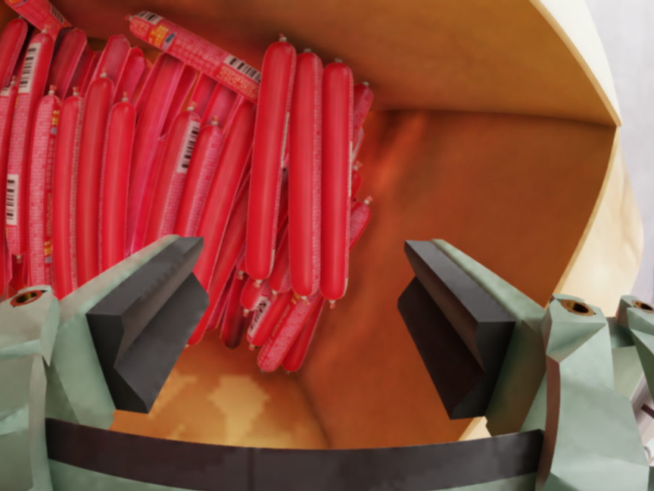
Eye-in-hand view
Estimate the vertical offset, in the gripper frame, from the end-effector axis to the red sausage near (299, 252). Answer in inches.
down by 0.8 in
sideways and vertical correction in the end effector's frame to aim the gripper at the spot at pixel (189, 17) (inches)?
left by 2.7 in / up by 4.7 in
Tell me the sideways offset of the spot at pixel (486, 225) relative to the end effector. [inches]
right by 3.1 in
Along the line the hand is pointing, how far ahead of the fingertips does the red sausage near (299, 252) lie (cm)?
8.4 cm
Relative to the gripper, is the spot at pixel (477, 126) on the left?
no
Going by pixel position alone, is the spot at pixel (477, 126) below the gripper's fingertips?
no
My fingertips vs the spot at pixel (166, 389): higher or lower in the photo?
higher
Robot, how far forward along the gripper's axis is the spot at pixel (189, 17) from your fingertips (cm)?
9.9 cm
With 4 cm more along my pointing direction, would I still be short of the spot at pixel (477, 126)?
yes
